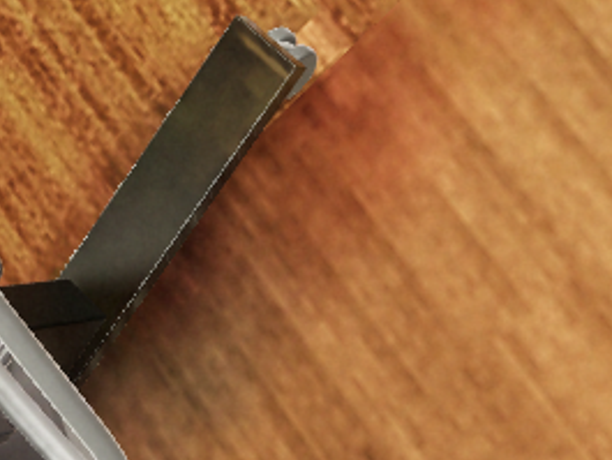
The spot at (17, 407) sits 0.6 meters from the camera.
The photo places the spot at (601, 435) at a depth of 1.2 meters.
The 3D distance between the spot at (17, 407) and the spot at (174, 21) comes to 0.8 meters.
